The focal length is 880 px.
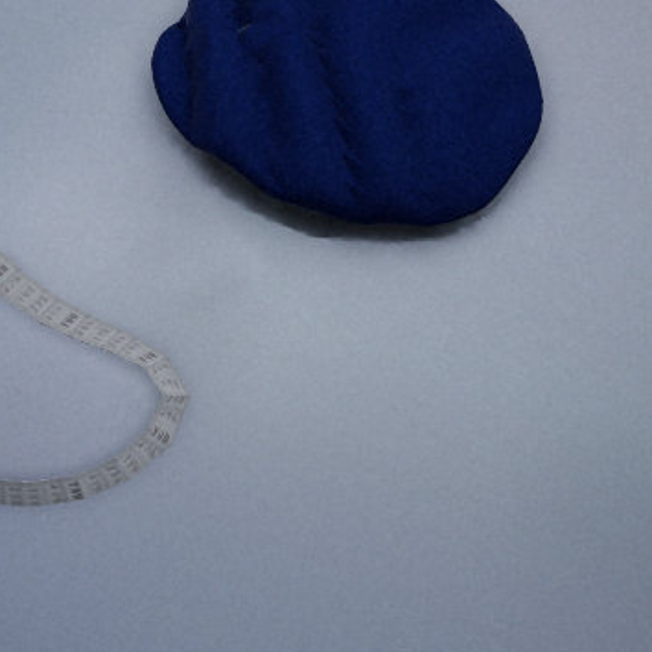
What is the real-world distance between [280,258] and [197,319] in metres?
0.059

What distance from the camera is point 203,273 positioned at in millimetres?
509

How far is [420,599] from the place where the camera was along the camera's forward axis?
45.2 centimetres

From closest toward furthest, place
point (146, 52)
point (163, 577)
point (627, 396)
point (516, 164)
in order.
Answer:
1. point (163, 577)
2. point (627, 396)
3. point (516, 164)
4. point (146, 52)

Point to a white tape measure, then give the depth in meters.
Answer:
(124, 468), 0.466 meters

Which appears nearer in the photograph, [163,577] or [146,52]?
[163,577]

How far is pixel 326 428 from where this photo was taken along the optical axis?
48.1 cm

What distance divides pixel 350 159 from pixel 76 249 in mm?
166

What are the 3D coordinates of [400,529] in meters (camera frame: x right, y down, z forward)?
(0.039, 0.104, 0.464)

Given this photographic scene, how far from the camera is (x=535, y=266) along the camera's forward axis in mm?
516

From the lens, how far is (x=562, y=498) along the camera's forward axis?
47.1cm

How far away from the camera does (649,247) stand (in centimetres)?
52.3

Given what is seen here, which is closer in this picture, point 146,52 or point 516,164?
point 516,164

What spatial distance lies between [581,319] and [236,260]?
0.203m

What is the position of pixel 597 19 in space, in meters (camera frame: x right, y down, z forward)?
(0.188, -0.212, 0.581)

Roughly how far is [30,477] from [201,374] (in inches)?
3.93

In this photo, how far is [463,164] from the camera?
0.503 m

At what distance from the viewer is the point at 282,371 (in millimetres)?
491
